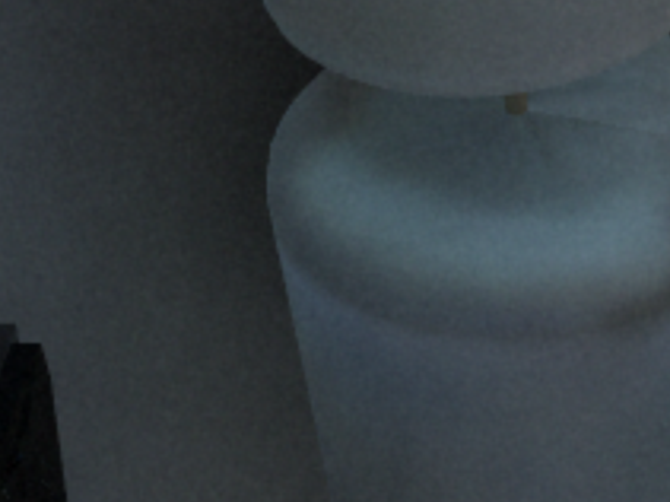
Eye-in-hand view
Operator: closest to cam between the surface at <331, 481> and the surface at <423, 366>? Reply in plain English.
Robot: The surface at <423, 366> is nearer.
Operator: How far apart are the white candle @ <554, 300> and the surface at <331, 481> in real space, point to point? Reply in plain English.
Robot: It's about 3.6 centimeters.
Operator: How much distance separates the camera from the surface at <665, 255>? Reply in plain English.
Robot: Depth: 14.0 centimeters.
